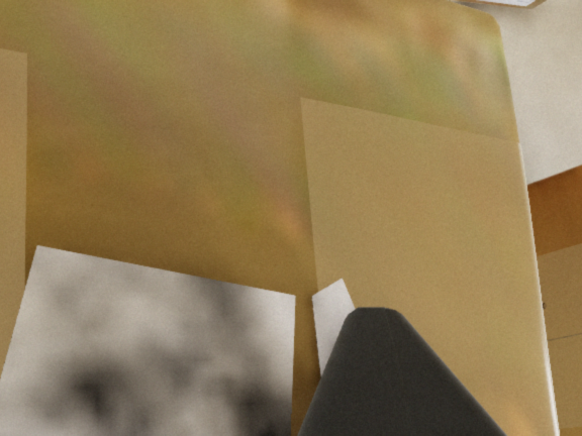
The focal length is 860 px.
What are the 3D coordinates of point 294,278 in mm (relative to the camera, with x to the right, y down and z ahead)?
(0, 6, 87)

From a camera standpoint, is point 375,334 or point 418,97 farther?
point 418,97

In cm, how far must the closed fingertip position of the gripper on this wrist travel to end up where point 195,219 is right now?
2.2

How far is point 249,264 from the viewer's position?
0.08m

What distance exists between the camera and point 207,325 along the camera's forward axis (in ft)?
0.26

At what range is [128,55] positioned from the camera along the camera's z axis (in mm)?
84

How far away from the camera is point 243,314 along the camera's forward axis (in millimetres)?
82

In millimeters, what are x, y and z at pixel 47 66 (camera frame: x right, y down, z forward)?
(-22, -14, 79)

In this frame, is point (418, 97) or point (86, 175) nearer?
point (86, 175)

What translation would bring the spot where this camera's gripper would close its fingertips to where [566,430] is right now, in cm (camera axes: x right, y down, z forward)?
(6.4, 4.2, 14.1)

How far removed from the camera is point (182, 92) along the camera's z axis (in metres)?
0.09

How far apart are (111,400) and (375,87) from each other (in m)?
0.05

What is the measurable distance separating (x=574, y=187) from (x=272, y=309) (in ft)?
0.49

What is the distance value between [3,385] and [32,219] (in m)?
0.01

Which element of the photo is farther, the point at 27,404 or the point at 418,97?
the point at 418,97

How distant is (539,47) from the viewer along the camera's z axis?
0.37 metres

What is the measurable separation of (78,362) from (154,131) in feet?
0.08

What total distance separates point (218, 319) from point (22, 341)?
0.02m

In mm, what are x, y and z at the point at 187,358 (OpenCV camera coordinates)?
(-9, 13, 78)

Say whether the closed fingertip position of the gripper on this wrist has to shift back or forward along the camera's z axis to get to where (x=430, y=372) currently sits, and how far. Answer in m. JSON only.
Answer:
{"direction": "back", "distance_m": 0.020}

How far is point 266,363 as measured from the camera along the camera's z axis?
0.269 ft

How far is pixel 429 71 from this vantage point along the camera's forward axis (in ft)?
0.35

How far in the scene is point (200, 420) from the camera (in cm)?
7.7

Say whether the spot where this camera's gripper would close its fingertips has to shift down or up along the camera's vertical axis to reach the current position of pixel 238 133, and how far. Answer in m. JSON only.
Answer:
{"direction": "up", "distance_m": 0.022}
